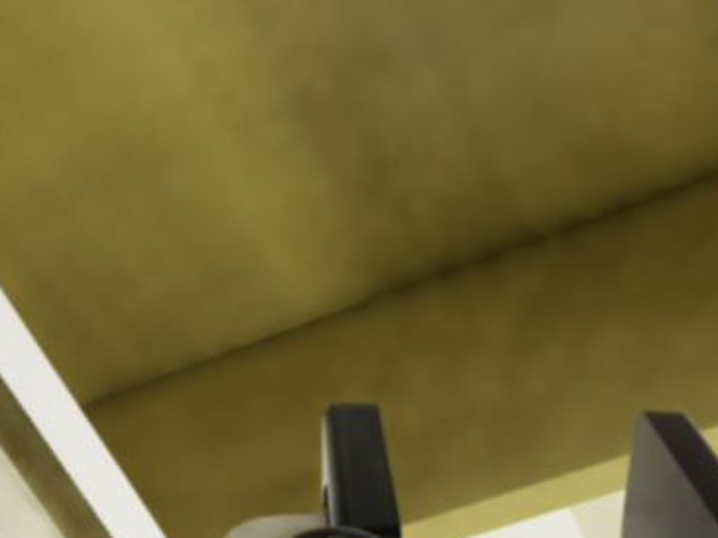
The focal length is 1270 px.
<question>So how far away from us is the spot at pixel <446, 136> in this picture?
(1) 47.9 centimetres
(2) 30.1 centimetres</question>
<answer>1</answer>
<question>Out of the spot at pixel <385, 240> and the spot at pixel <116, 535>, which one is the farther away?
(1) the spot at pixel <385, 240>
(2) the spot at pixel <116, 535></question>
<answer>1</answer>
<question>Checking: how far is the spot at pixel <587, 456> from my camera right now?
(1) 24.5 centimetres
(2) 37.7 centimetres
(3) 57.9 centimetres
(4) 15.9 centimetres</question>
<answer>2</answer>
<question>Guess how far the spot at pixel <658, 38> is from the lens.
(1) 45.7 centimetres
(2) 27.1 centimetres</question>
<answer>1</answer>
<question>Need depth of the spot at pixel <550, 97> from the camera.
(1) 75.1 centimetres
(2) 47.0 centimetres
(3) 120.0 centimetres
(4) 191.8 centimetres</question>
<answer>2</answer>
<question>Estimate how far from the lens the spot at pixel <562, 264> is.
(1) 29.2 centimetres
(2) 18.0 centimetres
(3) 47.4 centimetres
(4) 76.9 centimetres</question>
<answer>3</answer>
<question>how far is it the spot at pixel <658, 38> to the spot at pixel <550, 97>
(1) 23.2 centimetres
(2) 7.6 centimetres
(3) 4.3 centimetres
(4) 13.3 centimetres</question>
<answer>3</answer>
